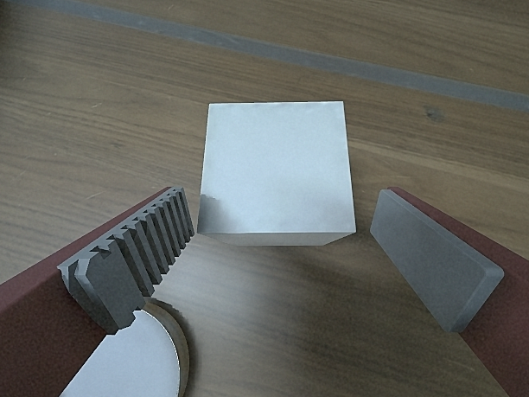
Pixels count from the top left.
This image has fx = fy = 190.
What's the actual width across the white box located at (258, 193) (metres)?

0.07 m.

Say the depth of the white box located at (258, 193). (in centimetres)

8 cm.

